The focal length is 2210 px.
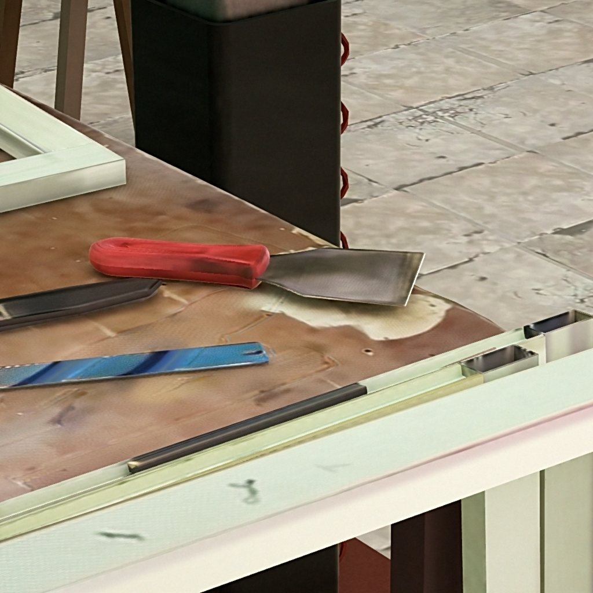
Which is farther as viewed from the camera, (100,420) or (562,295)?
(562,295)

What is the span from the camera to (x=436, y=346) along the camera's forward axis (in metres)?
1.289

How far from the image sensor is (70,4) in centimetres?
338.4

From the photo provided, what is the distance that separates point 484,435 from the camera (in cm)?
114.9

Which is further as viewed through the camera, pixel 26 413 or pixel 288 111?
pixel 288 111

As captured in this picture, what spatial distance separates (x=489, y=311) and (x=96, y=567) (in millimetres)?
2353

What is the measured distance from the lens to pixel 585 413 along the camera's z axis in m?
1.179

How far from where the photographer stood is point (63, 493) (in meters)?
1.118

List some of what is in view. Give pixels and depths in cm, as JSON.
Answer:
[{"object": "red handled scraper", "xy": [313, 268], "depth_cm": 136.9}, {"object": "scissors", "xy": [29, 307], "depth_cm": 132.3}, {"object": "blue hacksaw blade", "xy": [74, 367], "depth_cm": 125.9}, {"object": "brown wooden stool", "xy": [72, 65], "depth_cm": 341.7}]

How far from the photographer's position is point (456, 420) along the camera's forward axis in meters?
1.167

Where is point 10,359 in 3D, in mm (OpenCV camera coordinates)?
(-165, 36, 1276)

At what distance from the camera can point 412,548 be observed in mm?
1328

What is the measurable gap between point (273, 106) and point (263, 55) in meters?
0.055

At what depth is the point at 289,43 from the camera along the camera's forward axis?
6.938 ft

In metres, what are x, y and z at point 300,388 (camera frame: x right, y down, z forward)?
(0.002, 0.052, 1.240)

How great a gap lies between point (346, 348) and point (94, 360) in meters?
0.147

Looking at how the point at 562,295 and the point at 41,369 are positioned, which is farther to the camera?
the point at 562,295

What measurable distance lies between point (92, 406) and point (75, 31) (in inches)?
88.32
